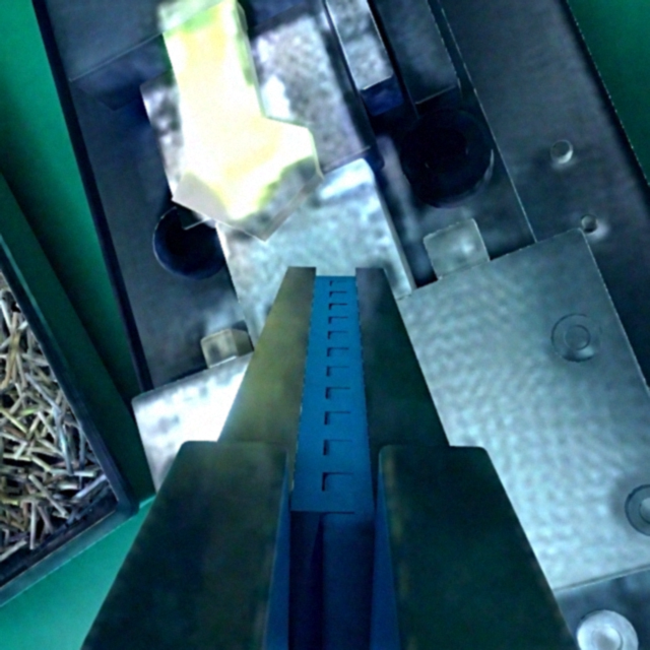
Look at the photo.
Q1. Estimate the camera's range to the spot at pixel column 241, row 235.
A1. 133 millimeters

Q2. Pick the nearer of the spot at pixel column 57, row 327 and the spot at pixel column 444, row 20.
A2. the spot at pixel column 444, row 20

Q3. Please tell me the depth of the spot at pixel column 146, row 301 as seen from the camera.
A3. 150 millimeters

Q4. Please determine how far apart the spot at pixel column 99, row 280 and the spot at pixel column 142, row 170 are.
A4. 141 millimeters

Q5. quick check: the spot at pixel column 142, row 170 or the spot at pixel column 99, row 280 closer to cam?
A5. the spot at pixel column 142, row 170

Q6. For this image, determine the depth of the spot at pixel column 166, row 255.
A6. 140 millimeters

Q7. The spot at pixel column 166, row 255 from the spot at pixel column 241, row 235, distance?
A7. 19 millimeters

